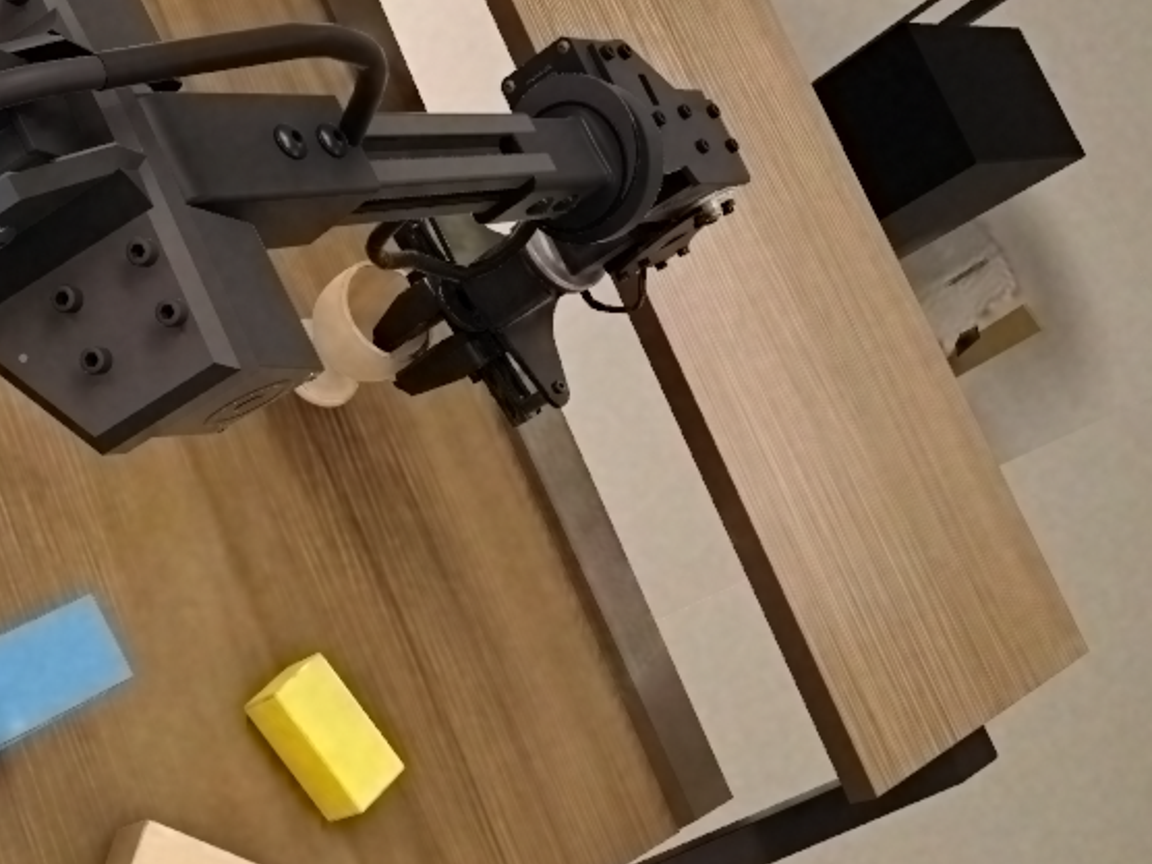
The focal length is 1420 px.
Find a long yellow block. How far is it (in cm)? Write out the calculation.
Pixel: (330, 771)
Edges: (277, 675), (372, 801)
Span in pixels = √((372 − 277)² + (801 − 675)²) = 158 px
Real span ≈ 6.5 cm
Distance = focal length × real span ÷ span in pixels = 1420 × 6.5 ÷ 158 = 58.4 cm
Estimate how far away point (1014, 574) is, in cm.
70.2
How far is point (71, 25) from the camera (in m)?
0.250
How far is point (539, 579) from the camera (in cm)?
70.6
